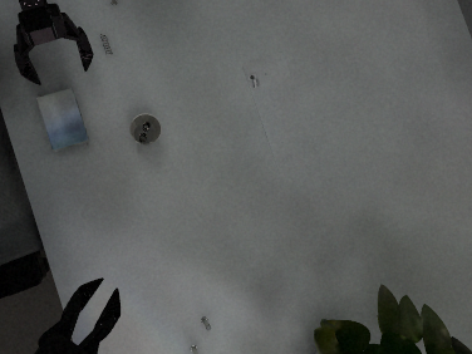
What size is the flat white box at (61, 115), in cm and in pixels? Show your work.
Physical size ≈ 12.4 cm
Opposite edges: (54, 93), (71, 146)
Apparent size = √((71 - 54)² + (146 - 93)²) = 56 px
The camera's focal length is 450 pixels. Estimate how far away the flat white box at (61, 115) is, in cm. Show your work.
Depth = focal length · physical size / apparent size = 450 · 12.4 / 56 = 99.6 cm
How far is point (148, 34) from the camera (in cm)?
106.0
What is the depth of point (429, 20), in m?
1.169
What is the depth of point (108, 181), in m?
1.012
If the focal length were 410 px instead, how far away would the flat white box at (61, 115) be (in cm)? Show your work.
Depth = focal length · physical size / apparent size = 410 · 12.4 / 56 = 90.8 cm
